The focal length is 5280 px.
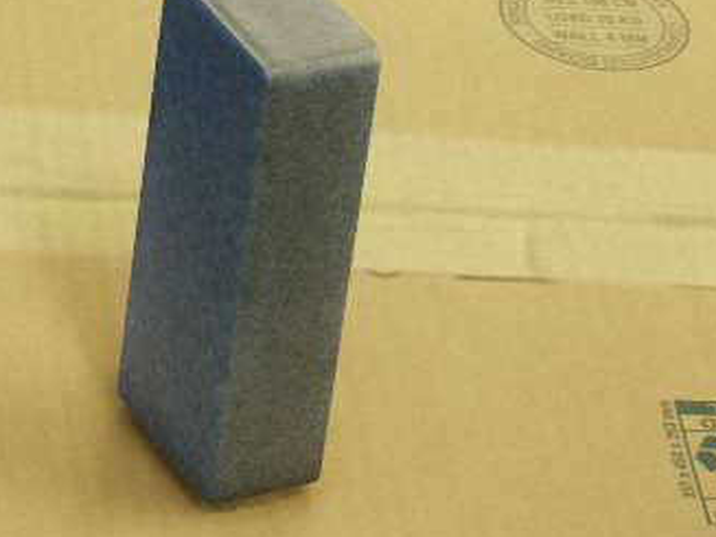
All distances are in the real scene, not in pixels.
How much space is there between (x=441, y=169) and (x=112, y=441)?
0.523ft

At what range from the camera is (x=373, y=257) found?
1.36m

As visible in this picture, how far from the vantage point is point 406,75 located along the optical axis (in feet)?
4.69

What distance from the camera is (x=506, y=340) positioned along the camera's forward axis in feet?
4.37

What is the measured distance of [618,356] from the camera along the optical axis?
1.33m

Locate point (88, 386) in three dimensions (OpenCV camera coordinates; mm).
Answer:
(-66, 29, 1293)

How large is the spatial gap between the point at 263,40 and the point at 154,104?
0.164 feet

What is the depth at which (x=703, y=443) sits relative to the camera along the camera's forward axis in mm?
1310

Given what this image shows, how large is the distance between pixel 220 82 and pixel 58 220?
0.504 feet

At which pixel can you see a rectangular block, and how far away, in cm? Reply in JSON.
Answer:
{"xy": [200, 305], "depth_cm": 123.6}

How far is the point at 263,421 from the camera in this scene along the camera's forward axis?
1.25m

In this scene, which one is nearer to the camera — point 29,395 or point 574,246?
point 29,395

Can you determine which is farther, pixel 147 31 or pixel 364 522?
pixel 147 31

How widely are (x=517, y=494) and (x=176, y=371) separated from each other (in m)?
0.09

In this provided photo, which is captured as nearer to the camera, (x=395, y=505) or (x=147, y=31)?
(x=395, y=505)

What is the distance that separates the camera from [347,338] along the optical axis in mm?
1325

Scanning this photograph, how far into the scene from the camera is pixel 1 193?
1.35 meters

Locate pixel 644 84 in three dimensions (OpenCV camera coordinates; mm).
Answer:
(79, -50, 1445)
